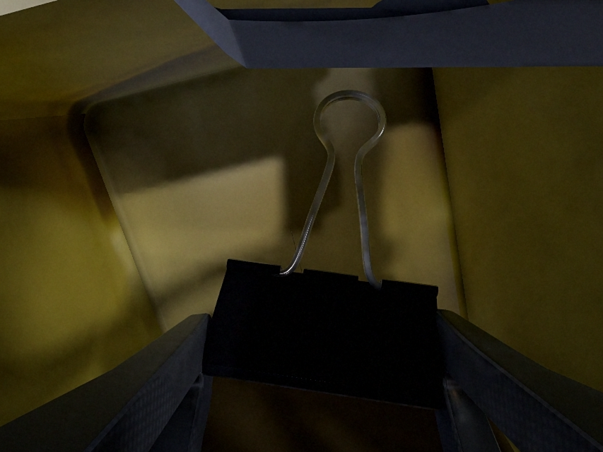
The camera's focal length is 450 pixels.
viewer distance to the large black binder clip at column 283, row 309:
10.4 centimeters
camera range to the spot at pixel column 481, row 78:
11.2 centimeters
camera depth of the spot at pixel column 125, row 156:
14.9 centimeters
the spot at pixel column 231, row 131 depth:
14.8 centimeters
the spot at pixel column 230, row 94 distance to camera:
14.4 centimeters
